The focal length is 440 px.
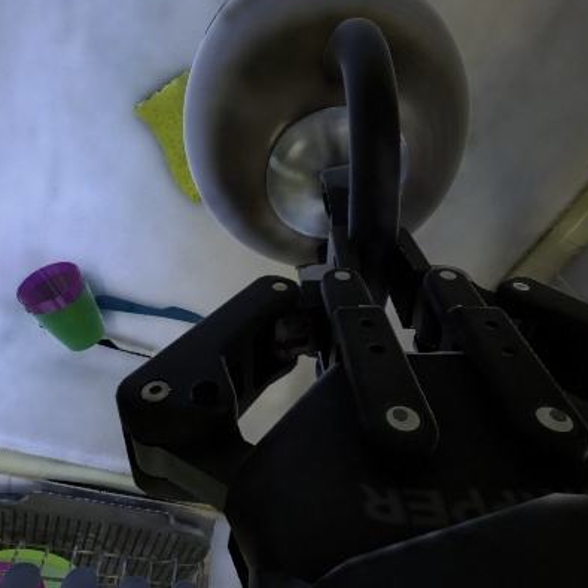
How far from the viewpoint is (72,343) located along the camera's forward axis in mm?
552

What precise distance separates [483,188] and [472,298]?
35.0 centimetres

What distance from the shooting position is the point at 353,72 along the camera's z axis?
0.483 feet

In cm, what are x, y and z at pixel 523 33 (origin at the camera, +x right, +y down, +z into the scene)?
(20.8, -23.7, 40.5)

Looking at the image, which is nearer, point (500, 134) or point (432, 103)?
point (432, 103)

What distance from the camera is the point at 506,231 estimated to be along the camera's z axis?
1.302 feet

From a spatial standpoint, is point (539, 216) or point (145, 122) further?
point (145, 122)

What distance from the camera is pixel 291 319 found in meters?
0.119

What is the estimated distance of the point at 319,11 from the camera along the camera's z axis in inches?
8.31

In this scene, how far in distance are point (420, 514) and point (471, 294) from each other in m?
0.067

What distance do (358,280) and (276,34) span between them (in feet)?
0.510

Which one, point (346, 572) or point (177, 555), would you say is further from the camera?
point (177, 555)

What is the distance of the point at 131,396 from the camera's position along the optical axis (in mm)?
81

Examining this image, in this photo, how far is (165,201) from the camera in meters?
0.508

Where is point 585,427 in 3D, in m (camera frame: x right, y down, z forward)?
(0.047, 0.022, 0.074)

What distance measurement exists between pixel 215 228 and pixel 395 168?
413 millimetres

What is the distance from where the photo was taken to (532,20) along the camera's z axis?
39.9 centimetres
